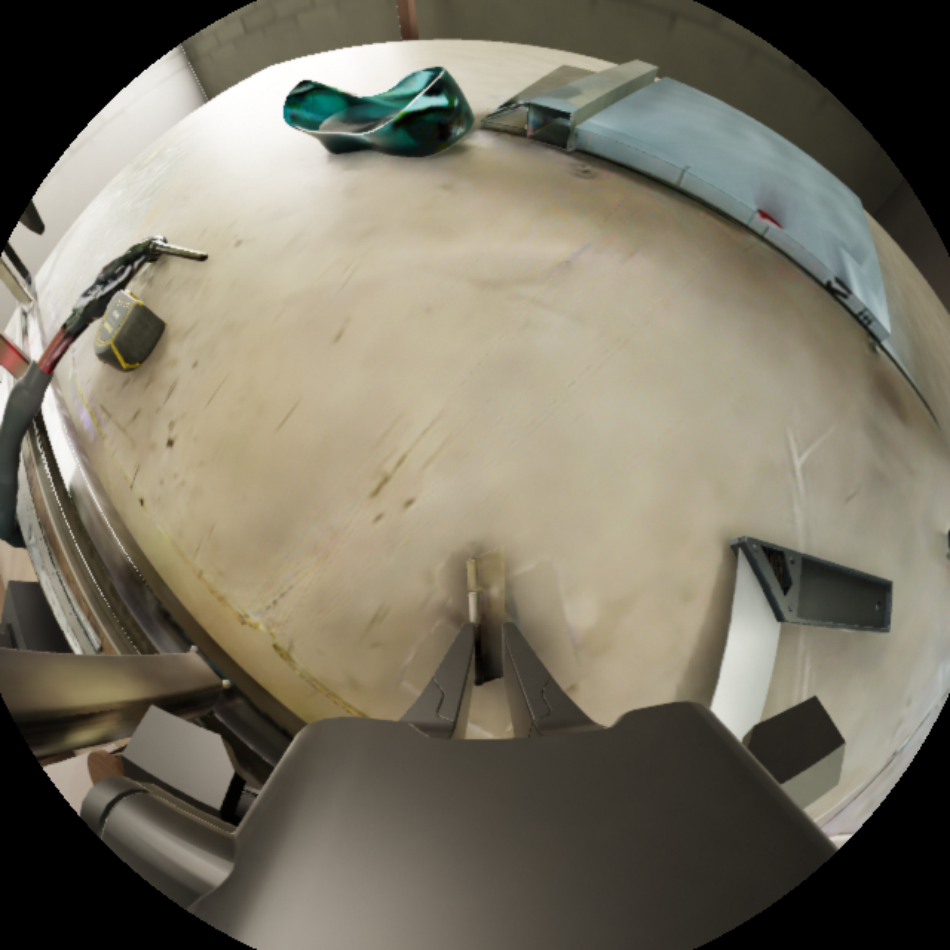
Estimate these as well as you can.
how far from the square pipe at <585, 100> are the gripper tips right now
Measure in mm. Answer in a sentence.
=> The distance from the fingertips to the square pipe at <585, 100> is 435 millimetres.
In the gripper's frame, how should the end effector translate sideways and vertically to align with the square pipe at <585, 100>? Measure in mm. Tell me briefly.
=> Move 101 millimetres right and 363 millimetres up.
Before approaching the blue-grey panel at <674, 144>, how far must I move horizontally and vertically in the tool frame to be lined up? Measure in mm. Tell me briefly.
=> It's 194 millimetres right and 332 millimetres up.
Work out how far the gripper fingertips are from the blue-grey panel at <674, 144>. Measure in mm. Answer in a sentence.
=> The blue-grey panel at <674, 144> is located 442 millimetres from the end effector's fingertips.
